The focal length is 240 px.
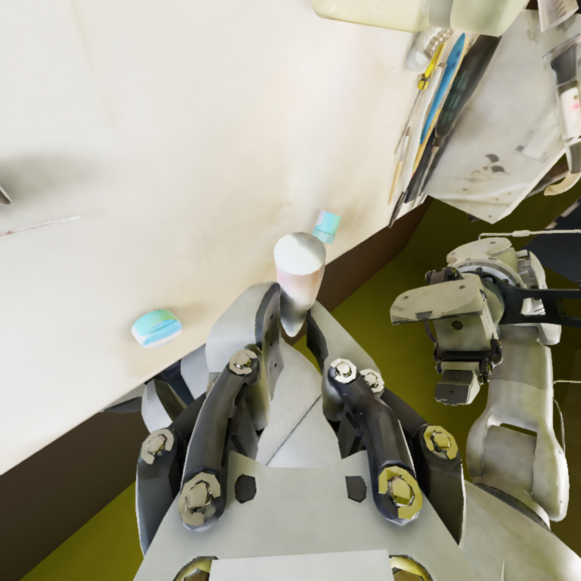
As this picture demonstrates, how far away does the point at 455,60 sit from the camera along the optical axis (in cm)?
27.8

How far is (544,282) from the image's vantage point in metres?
0.303

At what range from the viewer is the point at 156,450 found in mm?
69

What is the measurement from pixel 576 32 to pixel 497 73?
76 mm

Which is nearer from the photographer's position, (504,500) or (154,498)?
(154,498)

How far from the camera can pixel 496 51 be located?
35.1 centimetres

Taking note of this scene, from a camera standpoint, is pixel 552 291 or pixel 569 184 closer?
pixel 552 291

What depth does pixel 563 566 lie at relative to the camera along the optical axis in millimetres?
263

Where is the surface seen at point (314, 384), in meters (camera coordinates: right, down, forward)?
(0.037, 0.146, 0.377)

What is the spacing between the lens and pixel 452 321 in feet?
0.719

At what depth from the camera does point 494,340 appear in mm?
205

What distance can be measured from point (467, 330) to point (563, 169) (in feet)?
1.517

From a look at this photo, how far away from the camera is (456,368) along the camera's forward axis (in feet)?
0.643

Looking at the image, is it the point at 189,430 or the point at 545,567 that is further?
the point at 545,567

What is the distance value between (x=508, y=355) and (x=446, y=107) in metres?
0.471

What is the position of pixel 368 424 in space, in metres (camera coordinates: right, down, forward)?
(0.020, 0.034, 0.063)

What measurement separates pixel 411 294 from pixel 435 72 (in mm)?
266
